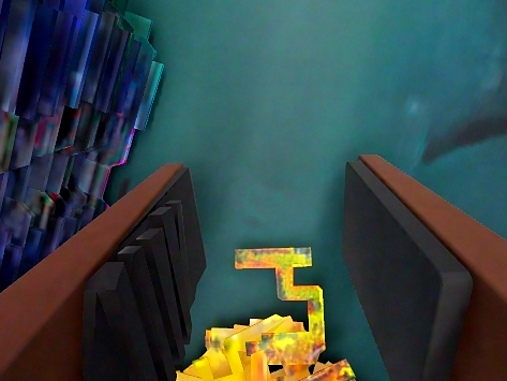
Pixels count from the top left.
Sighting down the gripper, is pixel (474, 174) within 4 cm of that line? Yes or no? no
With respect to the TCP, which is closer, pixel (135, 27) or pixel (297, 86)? pixel (297, 86)
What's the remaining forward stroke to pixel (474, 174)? roughly 1.0 cm
